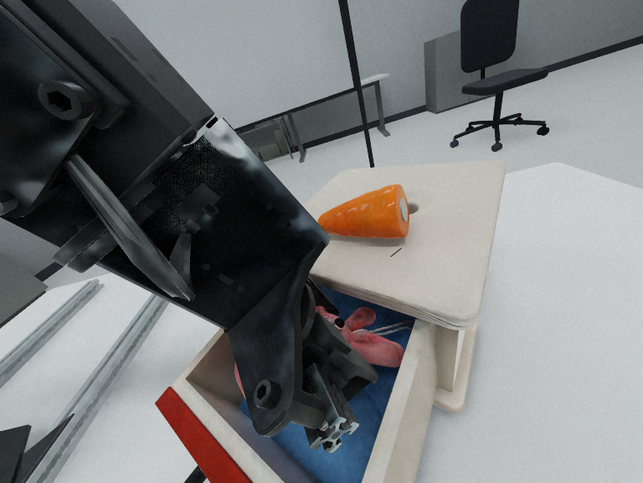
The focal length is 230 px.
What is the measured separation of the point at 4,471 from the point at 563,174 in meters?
0.669

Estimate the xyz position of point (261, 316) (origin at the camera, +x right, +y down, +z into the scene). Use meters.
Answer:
(-0.019, 0.023, 0.072)

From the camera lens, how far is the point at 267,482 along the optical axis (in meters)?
0.083

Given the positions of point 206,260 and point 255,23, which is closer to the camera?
point 206,260

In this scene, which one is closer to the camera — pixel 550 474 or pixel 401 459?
pixel 401 459

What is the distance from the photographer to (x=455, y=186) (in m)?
0.168

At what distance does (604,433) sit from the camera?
0.425ft

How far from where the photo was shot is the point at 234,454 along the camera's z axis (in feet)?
0.306

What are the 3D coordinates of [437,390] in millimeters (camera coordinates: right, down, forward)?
(79, 102, 158)

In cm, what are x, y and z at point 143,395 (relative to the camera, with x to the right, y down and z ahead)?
(-18.1, 15.7, 23.6)

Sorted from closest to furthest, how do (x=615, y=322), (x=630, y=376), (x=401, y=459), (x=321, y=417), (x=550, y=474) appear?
1. (x=321, y=417)
2. (x=401, y=459)
3. (x=550, y=474)
4. (x=630, y=376)
5. (x=615, y=322)

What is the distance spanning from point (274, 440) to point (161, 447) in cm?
13.3

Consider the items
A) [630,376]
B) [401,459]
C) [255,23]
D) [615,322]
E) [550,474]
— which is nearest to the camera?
[401,459]

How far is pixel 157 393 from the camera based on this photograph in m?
0.232

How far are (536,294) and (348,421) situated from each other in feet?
0.748

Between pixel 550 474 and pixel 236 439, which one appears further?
pixel 550 474

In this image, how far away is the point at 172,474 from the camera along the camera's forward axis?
0.174 metres

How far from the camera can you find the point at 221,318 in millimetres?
74

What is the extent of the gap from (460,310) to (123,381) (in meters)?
0.346

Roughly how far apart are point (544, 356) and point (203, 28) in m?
1.874

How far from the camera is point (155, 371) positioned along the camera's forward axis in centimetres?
25.5

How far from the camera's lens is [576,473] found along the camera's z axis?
122mm

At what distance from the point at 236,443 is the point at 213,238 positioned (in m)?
0.090
